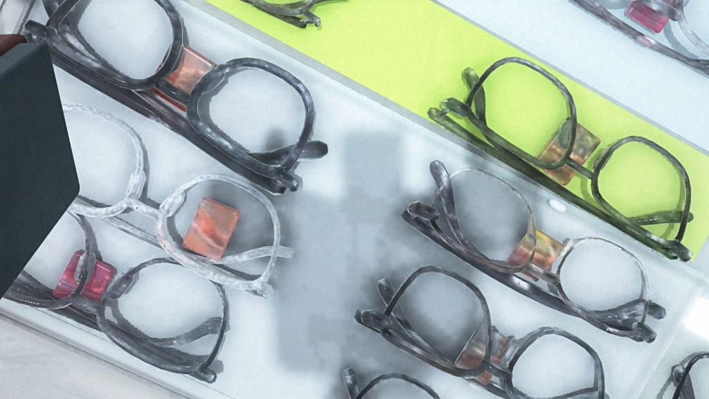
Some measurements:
Measured in 3D, the distance from point <54, 127> to point <23, 48> is 1 cm.
In camera coordinates, point <46, 107> has a depth of 9 cm.
In camera coordinates, point <29, 57> has a depth of 9 cm.
The camera sees point <3, 61> at a depth of 8 cm.
A straight line from point <46, 107> to point <19, 158> would be 1 cm long.
The camera sees point <23, 48> at a depth of 9 cm.
The distance between the camera and point <19, 158> comes out to 8 cm.
The estimated depth of point <54, 127> from the camera is 9 cm.
